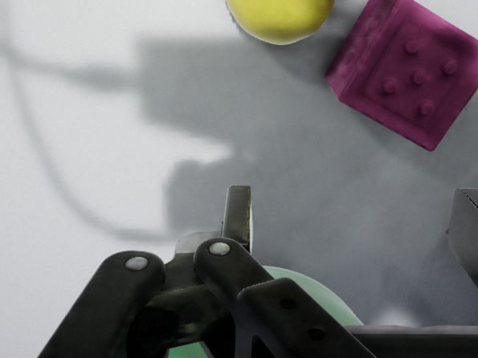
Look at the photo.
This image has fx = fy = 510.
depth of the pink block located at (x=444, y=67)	23cm
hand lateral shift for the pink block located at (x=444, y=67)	right 6cm
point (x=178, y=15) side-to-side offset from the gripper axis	left 7cm
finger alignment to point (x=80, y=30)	left 12cm and up 5cm
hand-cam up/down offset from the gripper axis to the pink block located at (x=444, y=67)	up 3cm
